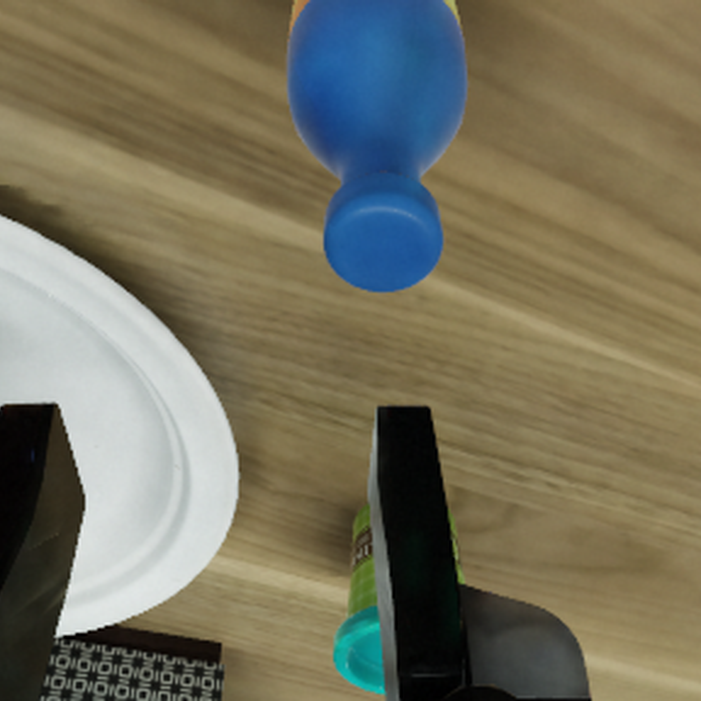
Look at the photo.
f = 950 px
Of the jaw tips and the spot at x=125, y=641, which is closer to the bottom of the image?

the spot at x=125, y=641

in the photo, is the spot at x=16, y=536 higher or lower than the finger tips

lower

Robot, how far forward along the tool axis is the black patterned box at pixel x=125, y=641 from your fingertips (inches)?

4.8

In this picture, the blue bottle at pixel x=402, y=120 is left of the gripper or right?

right

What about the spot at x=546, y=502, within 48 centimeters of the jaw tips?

yes

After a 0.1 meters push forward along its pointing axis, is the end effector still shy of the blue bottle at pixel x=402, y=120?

no

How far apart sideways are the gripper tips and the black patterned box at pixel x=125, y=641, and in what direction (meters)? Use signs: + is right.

-0.071

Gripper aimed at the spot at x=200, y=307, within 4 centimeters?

no

